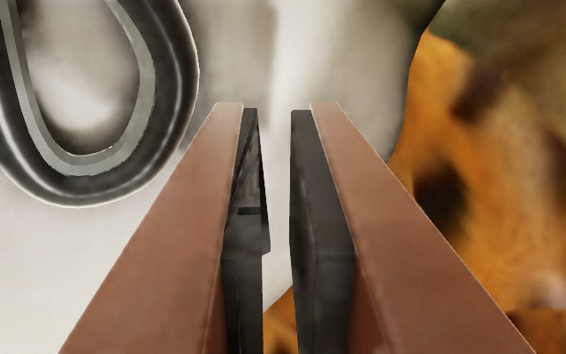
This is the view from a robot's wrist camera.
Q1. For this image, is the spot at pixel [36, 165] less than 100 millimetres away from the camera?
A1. Yes

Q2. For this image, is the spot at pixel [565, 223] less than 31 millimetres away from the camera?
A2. No

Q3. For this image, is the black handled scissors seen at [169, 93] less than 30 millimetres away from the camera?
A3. No

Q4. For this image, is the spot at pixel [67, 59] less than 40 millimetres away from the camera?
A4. No

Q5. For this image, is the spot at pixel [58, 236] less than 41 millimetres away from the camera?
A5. No

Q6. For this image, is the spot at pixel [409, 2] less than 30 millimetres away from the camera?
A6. No

